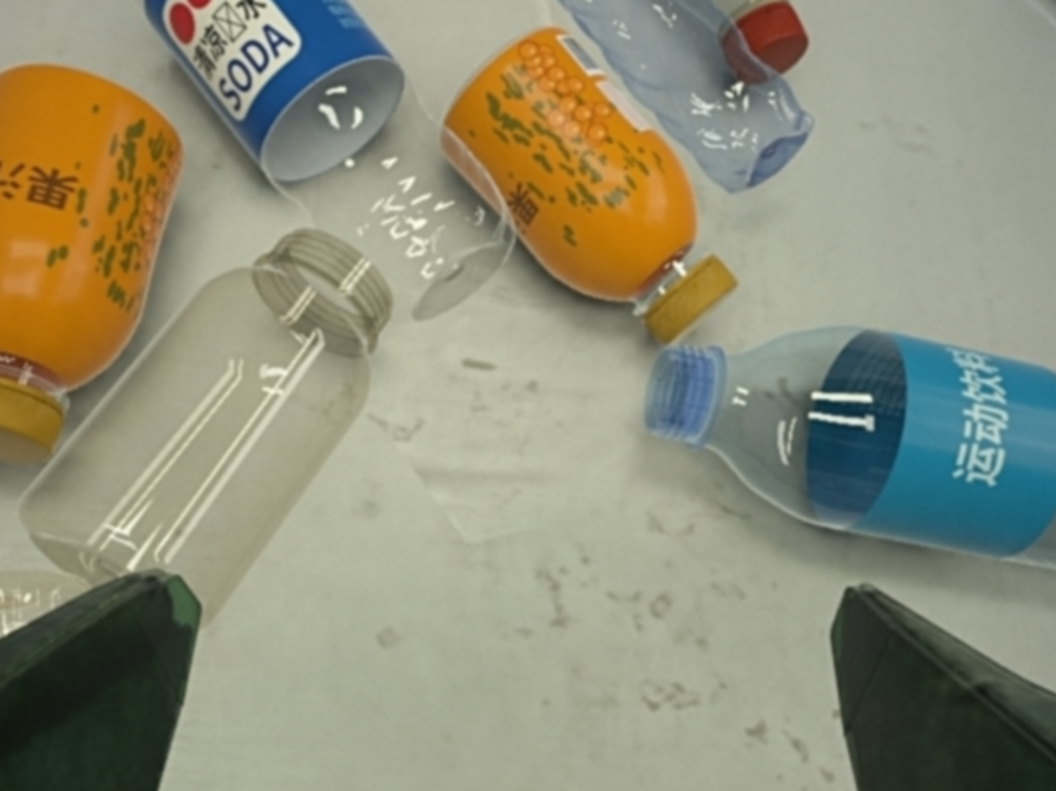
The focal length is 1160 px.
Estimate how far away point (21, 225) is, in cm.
34.1
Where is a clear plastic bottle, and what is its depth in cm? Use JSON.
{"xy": [948, 452], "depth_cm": 39.0}
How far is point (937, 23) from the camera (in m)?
0.568
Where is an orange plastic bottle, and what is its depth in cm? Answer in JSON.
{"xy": [55, 294], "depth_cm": 34.2}
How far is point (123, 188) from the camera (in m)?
0.362
